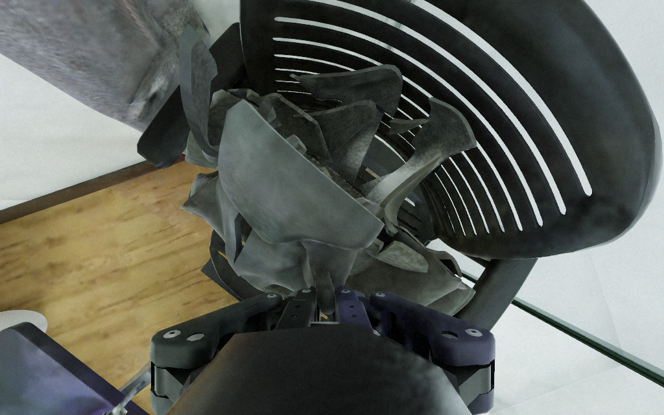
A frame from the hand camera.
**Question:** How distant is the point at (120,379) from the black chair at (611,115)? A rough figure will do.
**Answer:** 65 in.

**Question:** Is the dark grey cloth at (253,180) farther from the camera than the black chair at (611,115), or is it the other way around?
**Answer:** The black chair.

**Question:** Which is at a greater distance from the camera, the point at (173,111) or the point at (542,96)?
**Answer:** The point at (173,111).

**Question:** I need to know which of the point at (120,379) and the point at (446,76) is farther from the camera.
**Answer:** The point at (120,379).

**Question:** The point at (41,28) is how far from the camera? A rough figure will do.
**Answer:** 8 in.

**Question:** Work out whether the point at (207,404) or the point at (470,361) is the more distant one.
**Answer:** The point at (470,361).

